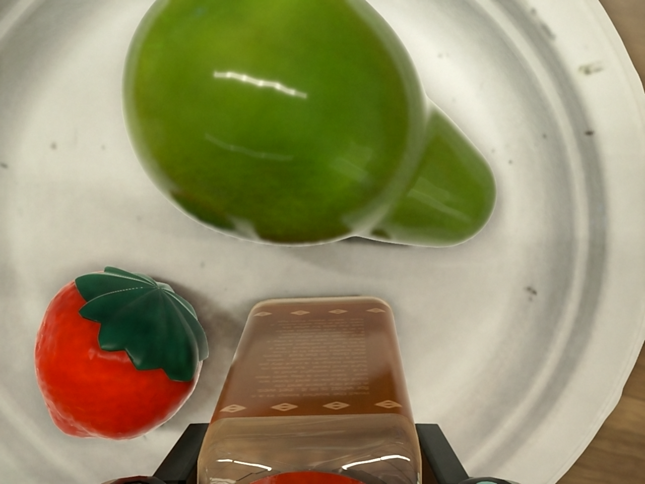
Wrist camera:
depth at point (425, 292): 20.8 centimetres.
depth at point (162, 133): 13.7 centimetres.
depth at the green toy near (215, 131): 13.2 centimetres.
